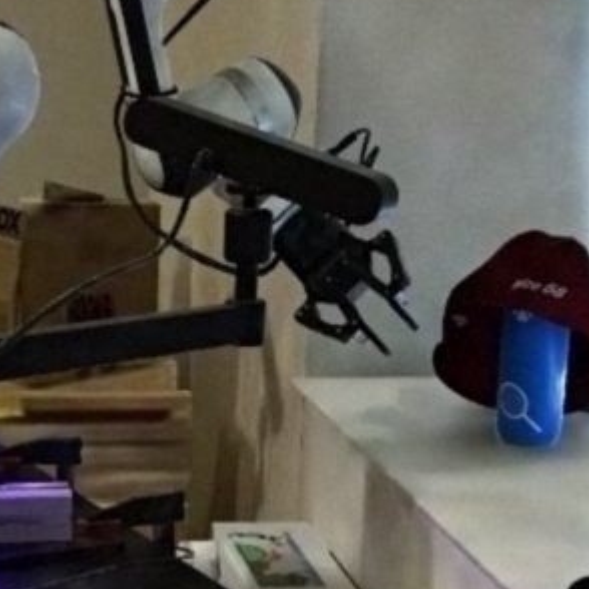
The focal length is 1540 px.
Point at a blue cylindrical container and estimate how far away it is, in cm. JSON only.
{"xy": [537, 345], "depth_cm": 161.5}
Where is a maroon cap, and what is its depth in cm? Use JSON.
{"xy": [535, 263], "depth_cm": 158.0}
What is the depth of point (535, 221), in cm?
198.4
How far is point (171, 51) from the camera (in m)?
3.174
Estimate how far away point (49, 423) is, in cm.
236.4
